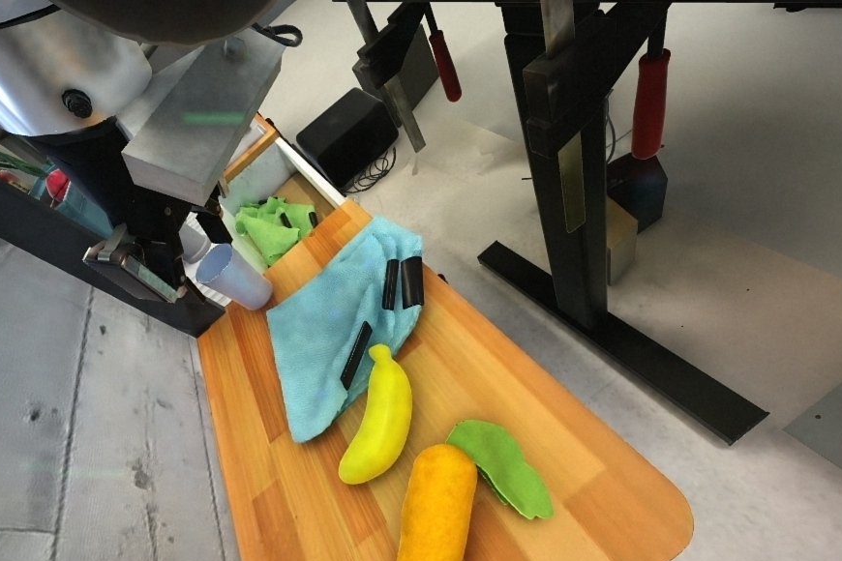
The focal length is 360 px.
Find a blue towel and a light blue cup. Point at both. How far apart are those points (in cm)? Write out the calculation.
Blue towel: at (381, 298), depth ≈ 30.8 cm
Light blue cup: at (225, 270), depth ≈ 34.8 cm
Gap across the image ≈ 15.1 cm
Depth gap = 34.8 - 30.8 = 4.0 cm
Total distance = sqrt(gap across the image^2 + depth gap^2) = sqrt(15.1^2 + 4.0^2) = 15.6 cm
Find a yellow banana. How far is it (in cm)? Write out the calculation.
Position in the image: (391, 432)
Opposite edges: (365, 481), (395, 362)
Apparent span = sqrt((395 - 365)^2 + (481 - 362)^2) = 123 px
Real span ≈ 7.8 cm
Depth = focal length * real span / apparent span = 360 * 7.8 / 123 = 22.8 cm
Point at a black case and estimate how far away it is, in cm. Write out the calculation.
Position in the image: (341, 147)
Opposite edges: (314, 165), (385, 106)
Apparent span = sqrt((385 - 314)^2 + (165 - 106)^2) = 92 px
Real span ≈ 37.2 cm
Depth = focal length * real span / apparent span = 360 * 37.2 / 92 = 145.6 cm
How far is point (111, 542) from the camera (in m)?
0.204
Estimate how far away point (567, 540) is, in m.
0.181
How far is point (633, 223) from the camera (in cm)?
70.8
